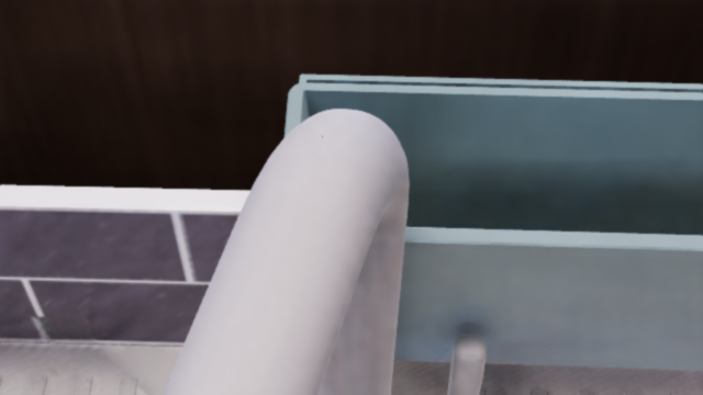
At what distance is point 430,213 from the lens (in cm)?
38.3

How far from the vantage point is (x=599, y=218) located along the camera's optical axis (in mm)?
382

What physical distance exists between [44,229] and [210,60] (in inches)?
6.44

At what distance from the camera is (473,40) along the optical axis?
0.527m

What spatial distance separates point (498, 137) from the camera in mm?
347

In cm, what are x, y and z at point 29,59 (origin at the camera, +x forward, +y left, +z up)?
(55.0, 15.3, 6.5)

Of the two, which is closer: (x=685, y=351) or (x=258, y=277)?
(x=258, y=277)

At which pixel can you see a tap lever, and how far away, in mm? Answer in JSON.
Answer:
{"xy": [471, 372], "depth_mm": 365}

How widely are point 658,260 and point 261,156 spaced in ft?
1.050

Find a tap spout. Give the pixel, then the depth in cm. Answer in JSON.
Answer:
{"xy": [293, 246], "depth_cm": 20.7}

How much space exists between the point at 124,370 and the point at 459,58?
0.681 ft

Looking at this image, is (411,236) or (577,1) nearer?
(411,236)

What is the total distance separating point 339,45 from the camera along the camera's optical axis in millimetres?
534

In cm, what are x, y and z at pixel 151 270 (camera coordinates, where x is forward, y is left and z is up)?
(42.6, 7.4, -2.7)

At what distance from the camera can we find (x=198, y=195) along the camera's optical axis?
397 mm

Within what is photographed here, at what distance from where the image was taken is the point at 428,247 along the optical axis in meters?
0.307

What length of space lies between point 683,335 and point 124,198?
192 mm

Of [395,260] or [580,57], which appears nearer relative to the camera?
[395,260]

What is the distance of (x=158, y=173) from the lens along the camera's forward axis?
24.51 inches
